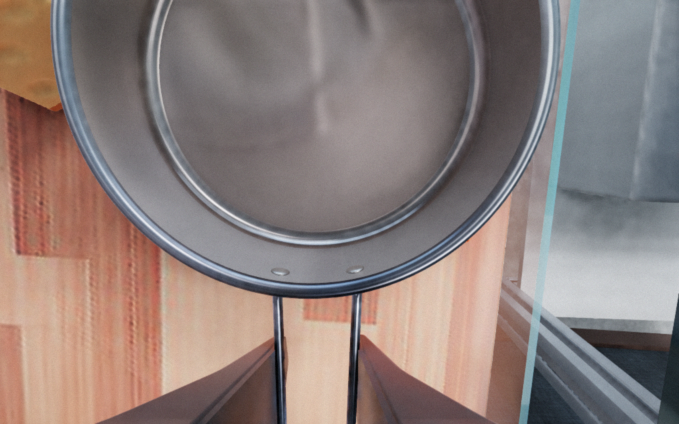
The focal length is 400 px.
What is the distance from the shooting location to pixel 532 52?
8.2 cm

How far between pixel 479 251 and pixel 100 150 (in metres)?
0.136

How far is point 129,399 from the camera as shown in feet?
0.575

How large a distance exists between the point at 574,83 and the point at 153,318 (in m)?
0.504

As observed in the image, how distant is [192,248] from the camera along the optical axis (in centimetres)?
8.7

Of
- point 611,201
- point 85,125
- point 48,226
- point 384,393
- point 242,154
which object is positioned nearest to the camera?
point 384,393

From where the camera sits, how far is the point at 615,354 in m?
0.676

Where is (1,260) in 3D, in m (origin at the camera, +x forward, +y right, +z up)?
(0.167, -0.141, -0.020)

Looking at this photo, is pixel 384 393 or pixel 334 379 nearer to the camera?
pixel 384 393

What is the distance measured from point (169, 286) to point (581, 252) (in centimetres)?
54.4

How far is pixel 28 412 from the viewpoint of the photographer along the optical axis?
177 mm

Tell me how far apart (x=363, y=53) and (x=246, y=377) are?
0.082 metres

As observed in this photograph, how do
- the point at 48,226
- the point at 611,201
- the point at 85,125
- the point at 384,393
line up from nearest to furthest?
1. the point at 384,393
2. the point at 85,125
3. the point at 48,226
4. the point at 611,201

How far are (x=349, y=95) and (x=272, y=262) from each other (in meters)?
0.048

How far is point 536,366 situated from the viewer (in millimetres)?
414

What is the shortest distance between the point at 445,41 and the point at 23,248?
7.10 inches

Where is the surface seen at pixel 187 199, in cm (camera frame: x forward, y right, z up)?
(10.4, -4.0, 0.3)

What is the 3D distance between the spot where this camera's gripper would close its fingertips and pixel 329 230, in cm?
3.3

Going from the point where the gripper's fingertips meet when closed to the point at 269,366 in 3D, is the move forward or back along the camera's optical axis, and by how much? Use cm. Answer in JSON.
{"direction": "back", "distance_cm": 2.6}

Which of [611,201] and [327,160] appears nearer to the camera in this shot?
[327,160]

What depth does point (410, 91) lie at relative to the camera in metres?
0.106

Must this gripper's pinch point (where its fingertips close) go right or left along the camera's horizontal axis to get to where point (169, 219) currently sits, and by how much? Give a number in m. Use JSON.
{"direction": "left", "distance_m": 0.032}

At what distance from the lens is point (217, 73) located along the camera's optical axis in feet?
0.345

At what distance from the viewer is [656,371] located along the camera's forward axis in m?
0.626

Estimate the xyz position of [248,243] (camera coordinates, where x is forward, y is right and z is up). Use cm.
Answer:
(10.4, -2.4, -0.8)

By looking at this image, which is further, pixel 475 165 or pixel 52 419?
pixel 52 419

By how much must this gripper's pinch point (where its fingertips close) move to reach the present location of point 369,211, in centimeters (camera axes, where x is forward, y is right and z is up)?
(0.0, 1.4, 3.8)
